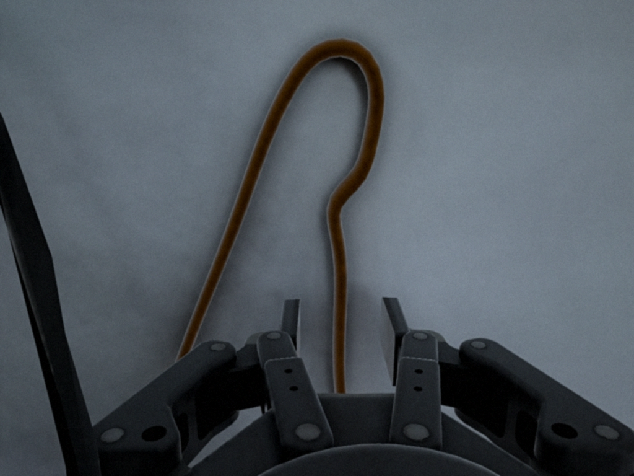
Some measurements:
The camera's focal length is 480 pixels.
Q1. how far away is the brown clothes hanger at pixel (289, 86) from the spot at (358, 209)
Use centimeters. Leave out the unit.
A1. 6.3

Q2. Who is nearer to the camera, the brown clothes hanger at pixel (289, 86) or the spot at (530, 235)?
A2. brown clothes hanger at pixel (289, 86)

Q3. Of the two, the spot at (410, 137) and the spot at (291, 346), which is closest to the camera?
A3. spot at (291, 346)

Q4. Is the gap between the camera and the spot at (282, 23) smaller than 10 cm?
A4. No

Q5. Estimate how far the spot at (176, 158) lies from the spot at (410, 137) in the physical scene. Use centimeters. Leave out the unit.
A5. 9.9

